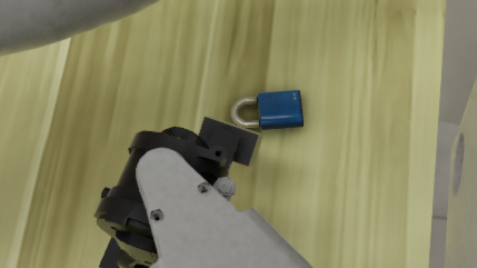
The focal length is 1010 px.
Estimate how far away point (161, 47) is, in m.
0.909
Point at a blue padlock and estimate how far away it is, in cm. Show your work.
Position in the image: (288, 105)
Edge pixels: (231, 113), (302, 108)
Size in pixels = √((302 - 231)² + (113 - 108)²) = 71 px
True size ≈ 6.0 cm
Depth = focal length × true size / size in pixels = 1010 × 6.0 / 71 = 85.4 cm
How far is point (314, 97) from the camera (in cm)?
87.4
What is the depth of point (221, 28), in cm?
91.4
